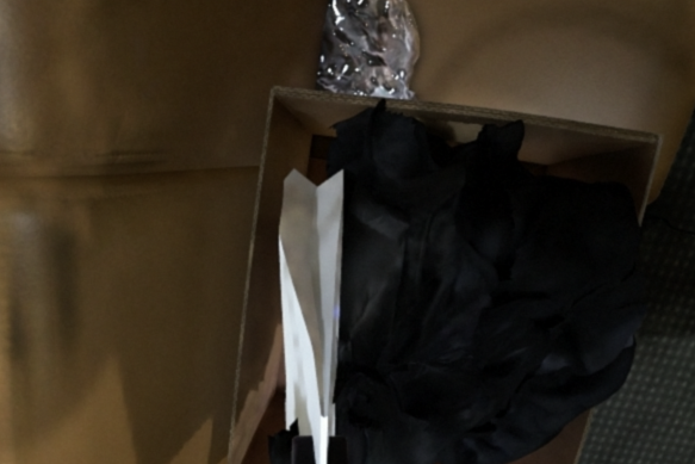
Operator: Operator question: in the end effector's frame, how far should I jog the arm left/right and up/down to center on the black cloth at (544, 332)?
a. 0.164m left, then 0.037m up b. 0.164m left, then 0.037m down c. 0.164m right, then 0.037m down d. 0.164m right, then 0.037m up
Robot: c
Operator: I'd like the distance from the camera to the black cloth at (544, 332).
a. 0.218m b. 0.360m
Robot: b
